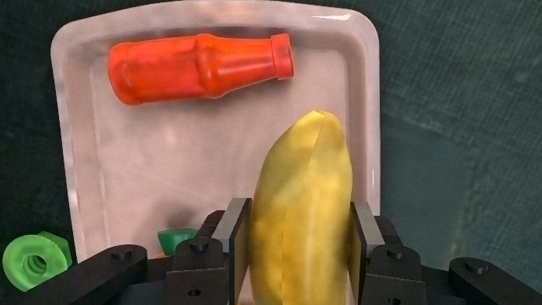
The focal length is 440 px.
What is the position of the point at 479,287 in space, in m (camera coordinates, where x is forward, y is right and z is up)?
(0.096, 0.046, -0.030)

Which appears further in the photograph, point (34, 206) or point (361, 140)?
point (34, 206)

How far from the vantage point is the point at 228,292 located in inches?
4.95

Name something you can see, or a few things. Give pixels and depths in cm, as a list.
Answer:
- red toy [242,64]: 18.4 cm
- yellow toy [319,175]: 13.4 cm

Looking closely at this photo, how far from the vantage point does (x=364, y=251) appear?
0.394 feet

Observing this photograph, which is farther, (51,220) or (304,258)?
(51,220)

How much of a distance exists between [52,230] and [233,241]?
15.9cm

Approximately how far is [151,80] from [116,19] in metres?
0.039

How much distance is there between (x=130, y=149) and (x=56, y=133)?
0.040 meters

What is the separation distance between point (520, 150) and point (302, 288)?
144 millimetres

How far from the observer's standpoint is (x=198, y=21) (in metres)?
0.195

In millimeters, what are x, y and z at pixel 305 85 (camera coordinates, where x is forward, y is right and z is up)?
(209, 17, 32)

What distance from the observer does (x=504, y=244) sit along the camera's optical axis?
0.226m

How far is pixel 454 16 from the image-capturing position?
0.200 meters

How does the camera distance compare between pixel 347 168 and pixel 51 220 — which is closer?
pixel 347 168

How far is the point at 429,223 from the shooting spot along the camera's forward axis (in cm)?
22.6

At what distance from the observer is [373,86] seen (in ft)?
0.646

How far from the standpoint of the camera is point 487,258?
0.749 ft
